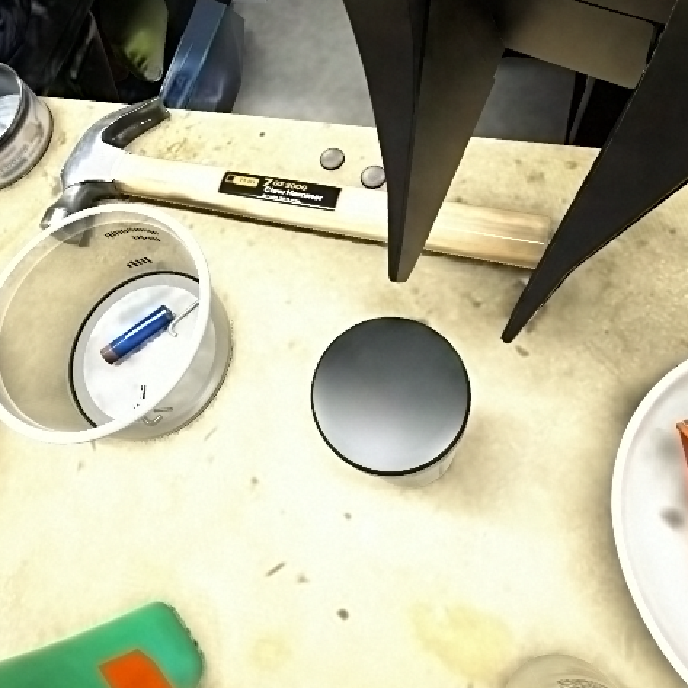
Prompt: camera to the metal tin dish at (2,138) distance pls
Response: 340 millimetres

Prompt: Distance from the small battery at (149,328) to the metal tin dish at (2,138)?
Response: 171 millimetres

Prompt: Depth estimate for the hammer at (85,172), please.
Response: 332 millimetres

